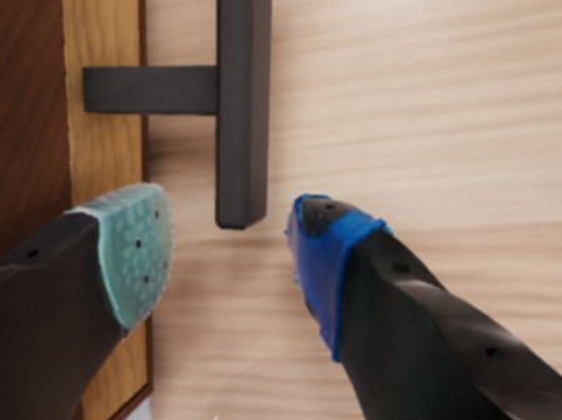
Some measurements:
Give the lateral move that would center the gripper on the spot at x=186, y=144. left: 1.7 centimeters
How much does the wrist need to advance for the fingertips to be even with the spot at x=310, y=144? 2.6 centimeters
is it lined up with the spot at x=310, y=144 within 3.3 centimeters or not yes
